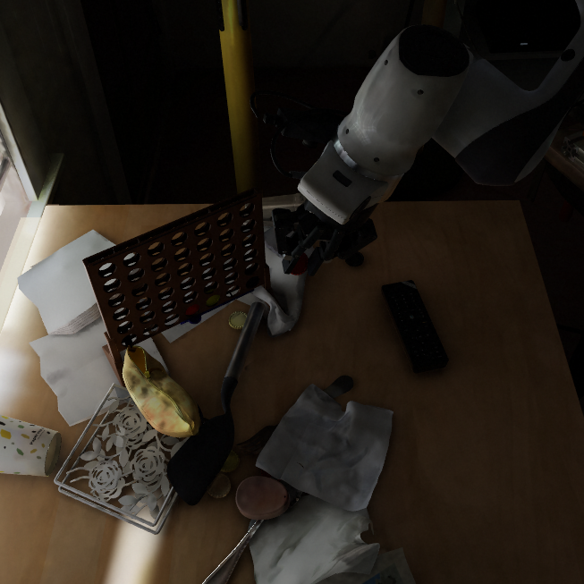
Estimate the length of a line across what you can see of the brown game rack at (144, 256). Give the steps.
Physical size ≈ 25.9 cm
Edge pixels: (103, 323), (265, 255)
Apparent size = √((265 - 103)² + (323 - 255)²) = 176 px
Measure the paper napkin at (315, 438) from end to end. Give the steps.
Physical size ≈ 15.0 cm
Edge pixels: (279, 423), (382, 466)
Apparent size = √((382 - 279)² + (466 - 423)²) = 112 px
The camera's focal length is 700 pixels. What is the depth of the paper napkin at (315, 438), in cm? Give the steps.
Depth = focal length × physical size / apparent size = 700 × 15.0 / 112 = 93.8 cm
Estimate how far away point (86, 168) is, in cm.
177.6
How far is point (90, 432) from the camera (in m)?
1.01
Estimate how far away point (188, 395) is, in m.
0.96
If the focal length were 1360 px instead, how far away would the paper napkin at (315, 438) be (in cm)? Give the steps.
Depth = focal length × physical size / apparent size = 1360 × 15.0 / 112 = 182.1 cm
